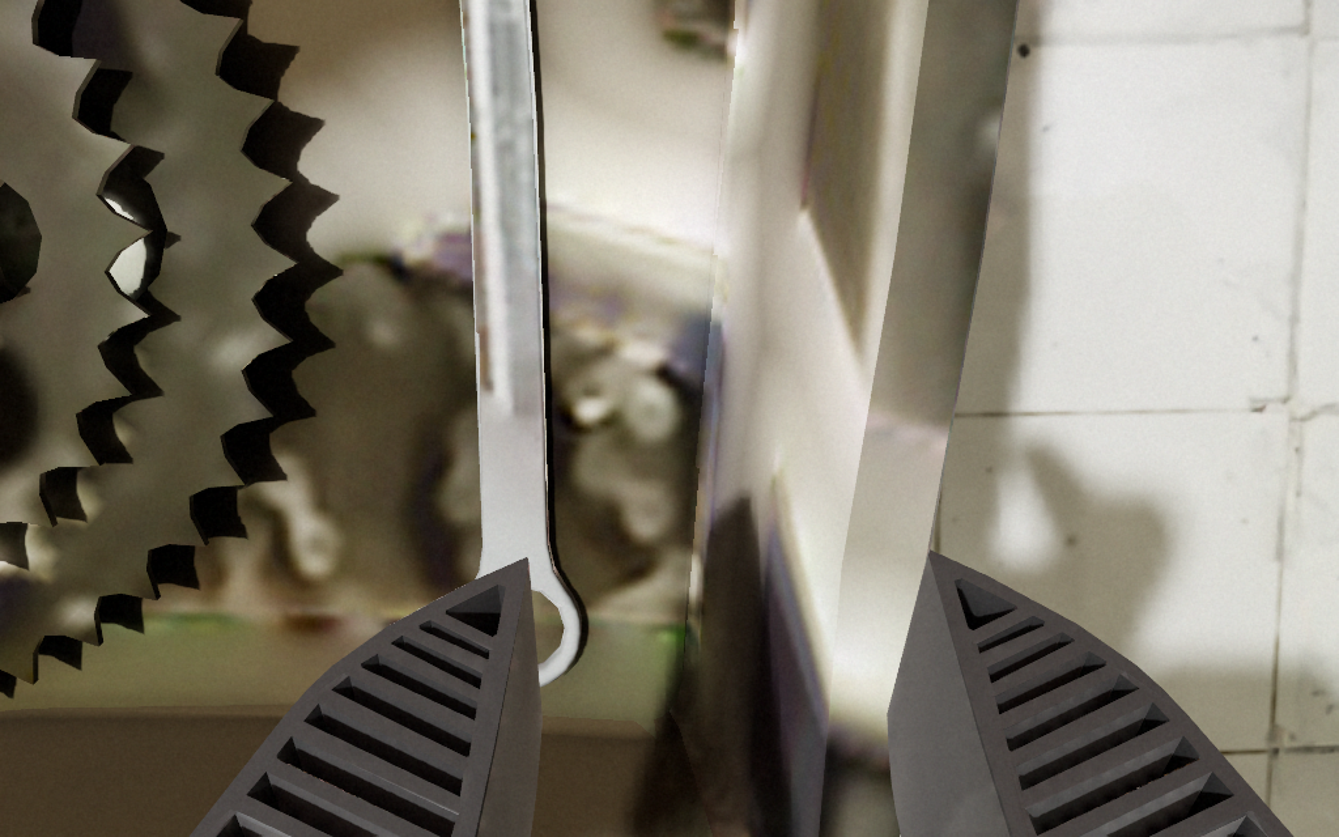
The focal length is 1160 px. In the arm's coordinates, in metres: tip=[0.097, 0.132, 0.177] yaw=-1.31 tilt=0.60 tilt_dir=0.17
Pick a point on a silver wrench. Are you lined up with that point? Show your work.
Silver wrench: pixel (502, 204)
Spot straight below the gripper: (659, 464)
Error right in the picture ≈ -0.027 m
Error up in the picture ≈ 0.046 m
Picture right, in the arm's axes = (cos(yaw), sin(yaw)) = (cos(-1.31), sin(-1.31)) = (0.258, -0.966)
Picture up, in the arm's axes = (-sin(yaw), cos(yaw)) = (0.966, 0.258)
Move = error right × picture right + error up × picture up = -0.027 × (0.258, -0.966) + 0.046 × (0.966, 0.258) = (0.037, 0.038) m
New position = tip + move = (0.097, 0.132) + (0.037, 0.038) = (0.134, 0.170) m
Distance to move = √(0.037² + 0.038²) = 0.053 m
Lined up (within 0.02 m)? 0.053 ≥ 0.02, so no
